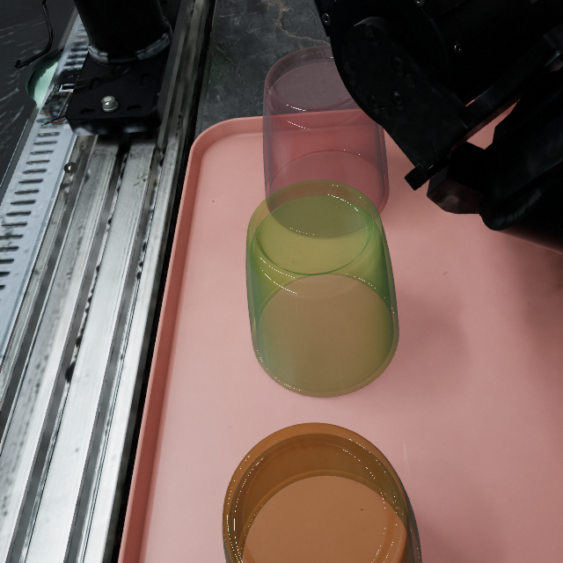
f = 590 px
the green glass at 318,260 - width: 7.1cm.
the green glass at 318,260 estimated length: 11.3cm.
depth at the green glass at 318,260: 26.1cm.
